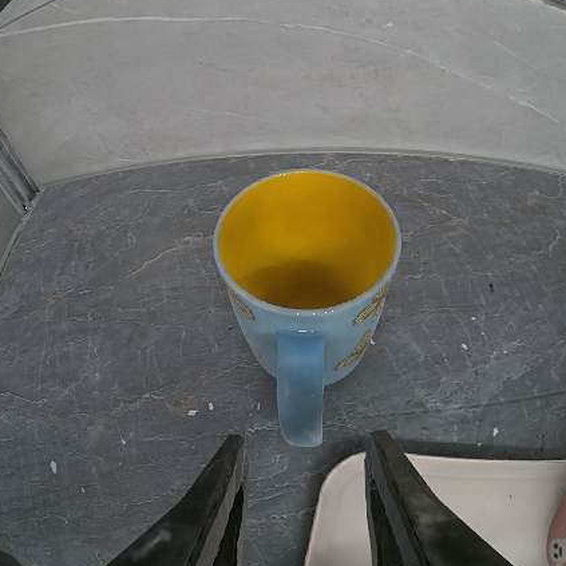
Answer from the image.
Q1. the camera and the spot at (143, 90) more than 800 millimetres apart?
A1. No.

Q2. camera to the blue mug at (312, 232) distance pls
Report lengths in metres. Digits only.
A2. 0.218

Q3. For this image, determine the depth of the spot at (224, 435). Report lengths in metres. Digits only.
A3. 0.217

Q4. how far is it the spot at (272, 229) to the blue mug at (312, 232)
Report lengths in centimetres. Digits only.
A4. 2.7

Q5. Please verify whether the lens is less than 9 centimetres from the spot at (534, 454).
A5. No.

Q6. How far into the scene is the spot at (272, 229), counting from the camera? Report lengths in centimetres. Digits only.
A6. 20.8

